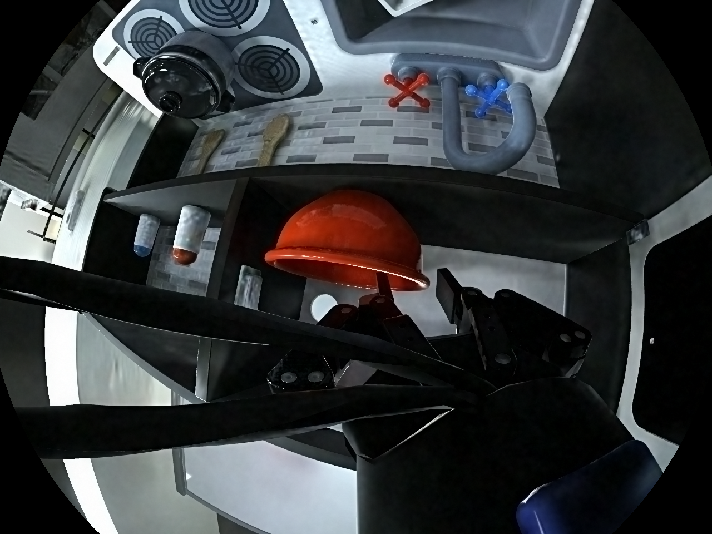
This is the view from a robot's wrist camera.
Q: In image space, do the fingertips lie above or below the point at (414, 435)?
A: In the photo, the fingertips are above the point at (414, 435).
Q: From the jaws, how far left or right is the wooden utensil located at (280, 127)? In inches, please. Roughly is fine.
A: Probably 6 inches left.
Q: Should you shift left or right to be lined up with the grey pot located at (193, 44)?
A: The answer is left.
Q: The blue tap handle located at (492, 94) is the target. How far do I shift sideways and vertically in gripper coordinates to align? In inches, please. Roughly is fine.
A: In the end effector's frame, pointing the fingers straight at the blue tap handle located at (492, 94) calls for a shift of 4 inches right and 7 inches up.
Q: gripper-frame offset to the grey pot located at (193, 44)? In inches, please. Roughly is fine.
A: Go 9 inches left, 10 inches up and 3 inches forward.
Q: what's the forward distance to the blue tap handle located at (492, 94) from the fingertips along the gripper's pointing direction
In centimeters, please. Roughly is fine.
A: 8 centimeters along the approach axis.
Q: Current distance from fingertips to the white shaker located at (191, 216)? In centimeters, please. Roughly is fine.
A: Approximately 22 centimeters.
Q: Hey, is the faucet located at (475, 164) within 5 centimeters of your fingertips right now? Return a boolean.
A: false
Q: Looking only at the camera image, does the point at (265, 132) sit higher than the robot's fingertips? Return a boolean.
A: True.
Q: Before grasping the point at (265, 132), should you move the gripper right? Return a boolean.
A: false
